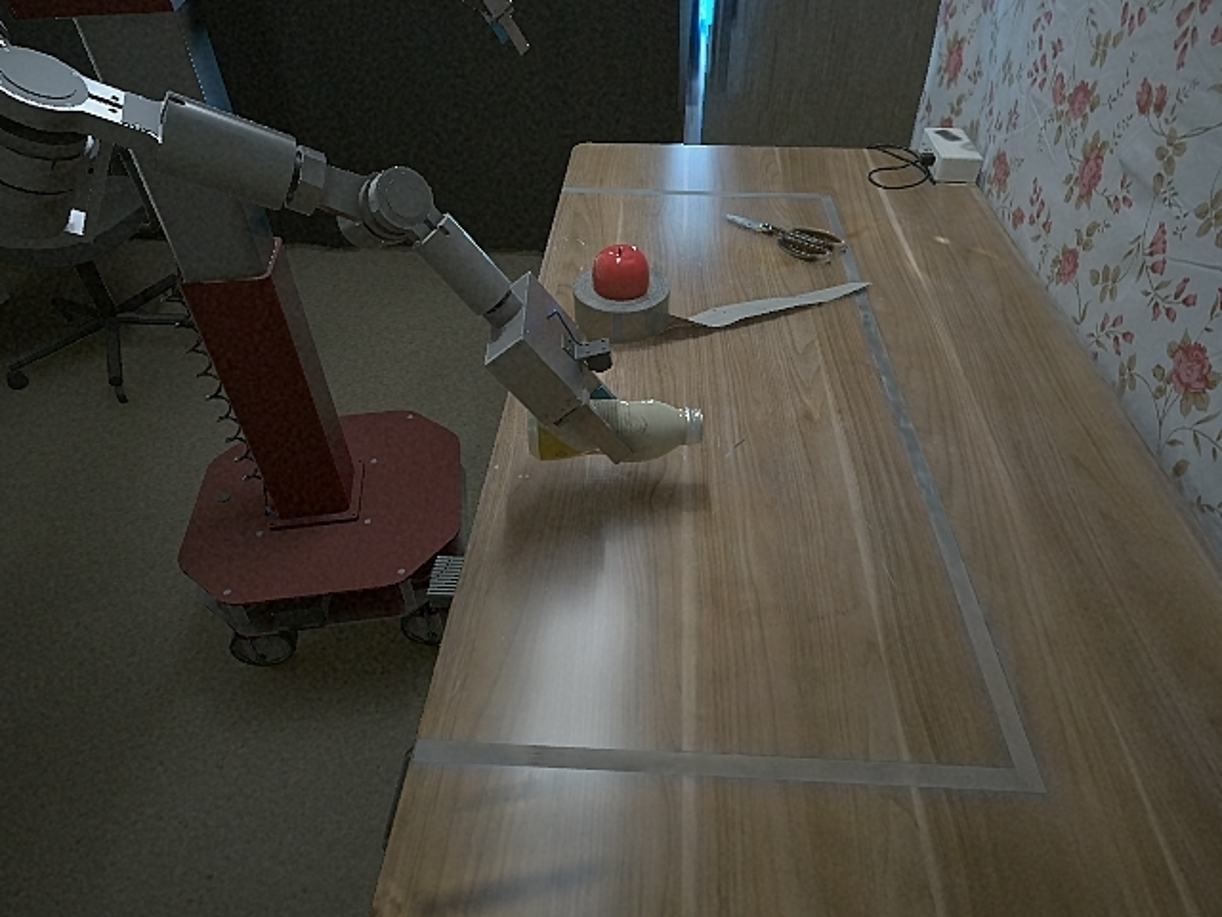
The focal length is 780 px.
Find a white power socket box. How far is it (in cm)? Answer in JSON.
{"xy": [949, 169], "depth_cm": 137.7}
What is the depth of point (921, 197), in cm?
135.5
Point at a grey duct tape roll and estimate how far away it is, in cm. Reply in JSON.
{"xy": [644, 319], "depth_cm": 102.3}
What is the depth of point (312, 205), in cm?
63.9
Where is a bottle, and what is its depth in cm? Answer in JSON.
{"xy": [648, 423], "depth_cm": 77.6}
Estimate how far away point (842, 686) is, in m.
0.67
